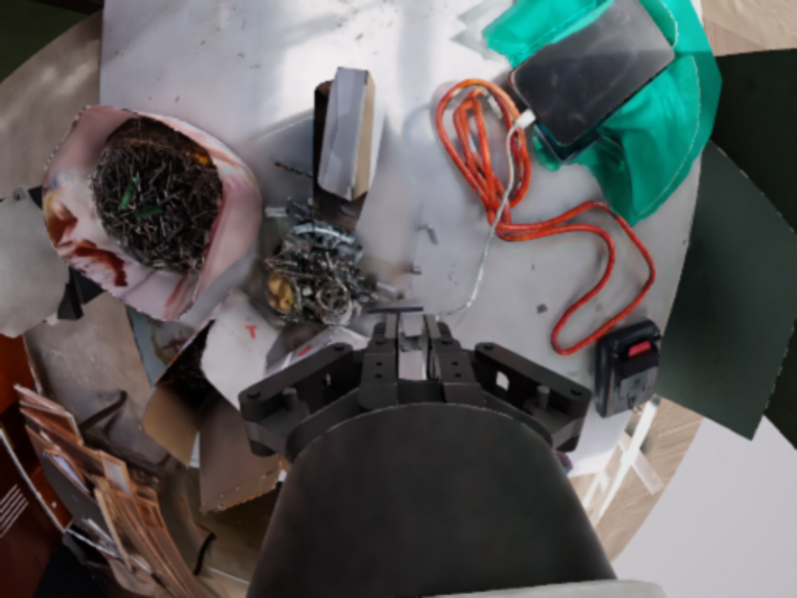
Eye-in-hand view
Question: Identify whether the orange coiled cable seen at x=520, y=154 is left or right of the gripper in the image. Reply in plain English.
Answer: right

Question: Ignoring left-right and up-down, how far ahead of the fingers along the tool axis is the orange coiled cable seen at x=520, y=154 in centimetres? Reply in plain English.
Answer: 10.8 centimeters or so.

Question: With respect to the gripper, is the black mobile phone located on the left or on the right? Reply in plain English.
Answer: Pretty sure it's right.

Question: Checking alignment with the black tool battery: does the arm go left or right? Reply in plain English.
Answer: I'd say right.

